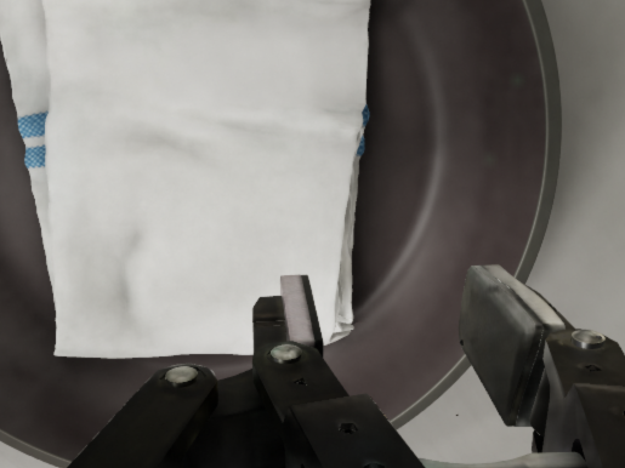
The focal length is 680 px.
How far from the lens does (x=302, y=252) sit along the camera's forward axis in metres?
0.317

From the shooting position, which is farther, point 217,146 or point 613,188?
point 613,188

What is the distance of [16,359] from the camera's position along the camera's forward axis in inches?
13.34

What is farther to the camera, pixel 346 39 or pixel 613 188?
pixel 613 188

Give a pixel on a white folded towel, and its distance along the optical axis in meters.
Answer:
(152, 224), 0.318 meters

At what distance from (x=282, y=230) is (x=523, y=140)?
0.111 metres

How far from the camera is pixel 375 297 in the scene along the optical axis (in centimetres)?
36.2

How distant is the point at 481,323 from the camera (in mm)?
155

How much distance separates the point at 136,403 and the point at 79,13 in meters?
0.234

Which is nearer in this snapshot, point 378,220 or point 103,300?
point 103,300

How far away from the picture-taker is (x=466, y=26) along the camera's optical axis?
1.009 feet

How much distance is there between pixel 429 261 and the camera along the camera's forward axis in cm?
35.1

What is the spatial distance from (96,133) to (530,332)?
0.228 meters

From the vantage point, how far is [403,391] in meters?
0.333

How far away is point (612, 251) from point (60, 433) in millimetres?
301

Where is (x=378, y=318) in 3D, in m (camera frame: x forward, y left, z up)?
(0.361, -0.034, -0.045)

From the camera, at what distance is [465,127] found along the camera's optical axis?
330mm

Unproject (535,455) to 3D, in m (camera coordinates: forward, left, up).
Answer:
(0.096, -0.031, -0.031)
